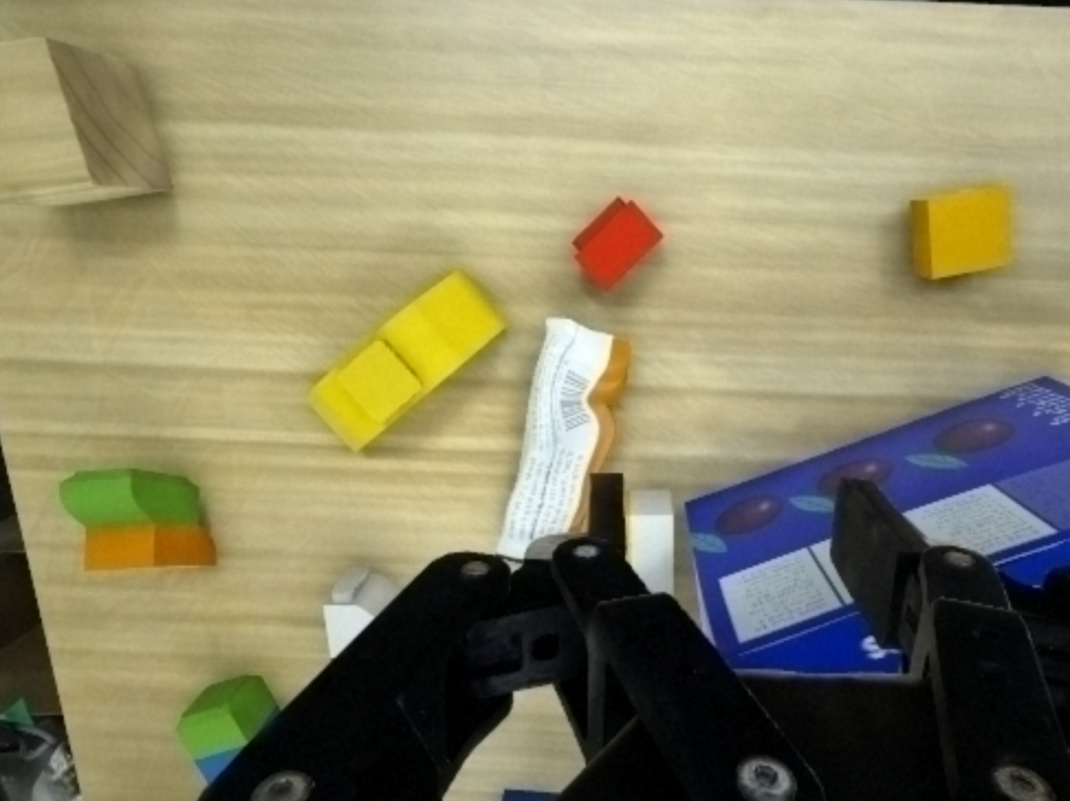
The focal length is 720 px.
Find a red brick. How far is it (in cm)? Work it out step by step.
Pixel: (630, 227)
Edges: (586, 270), (643, 213)
Size in the image = sqrt((643 - 586)^2 + (270 - 213)^2) = 81 px
Real size ≈ 3.1 cm
Depth = focal length * real size / size in the image = 720 * 3.1 / 81 = 27.6 cm
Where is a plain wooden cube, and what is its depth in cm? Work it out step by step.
Pixel: (78, 122)
Edges: (27, 37), (54, 204)
Size in the image = sqrt((54 - 27)^2 + (204 - 37)^2) = 169 px
Real size ≈ 6.3 cm
Depth = focal length * real size / size in the image = 720 * 6.3 / 169 = 26.8 cm
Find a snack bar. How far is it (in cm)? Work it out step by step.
Pixel: (584, 441)
Edges: (523, 436), (609, 455)
Size in the image = sqrt((609 - 523)^2 + (455 - 436)^2) = 88 px
Real size ≈ 4.1 cm
Depth = focal length * real size / size in the image = 720 * 4.1 / 88 = 33.5 cm
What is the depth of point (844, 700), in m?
0.091
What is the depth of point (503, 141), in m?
0.308
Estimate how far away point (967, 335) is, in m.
0.329
